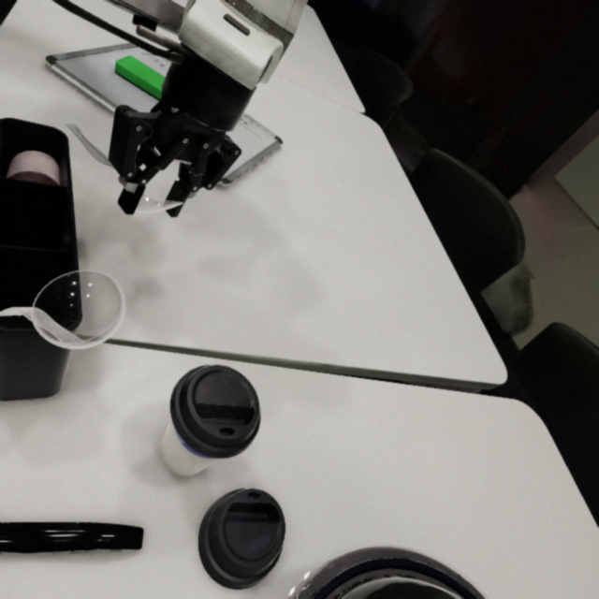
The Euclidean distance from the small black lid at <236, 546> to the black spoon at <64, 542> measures 136 millimeters.
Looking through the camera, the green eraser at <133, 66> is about 784 millimeters away.
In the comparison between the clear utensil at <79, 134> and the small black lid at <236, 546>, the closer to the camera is the small black lid.
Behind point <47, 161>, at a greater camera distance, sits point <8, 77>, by 208 millimeters.
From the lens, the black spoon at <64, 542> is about 332 millimeters away.
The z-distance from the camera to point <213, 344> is 522 millimeters.
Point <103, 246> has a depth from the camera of 535 millimeters.
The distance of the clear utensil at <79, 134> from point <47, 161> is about 105 millimeters.
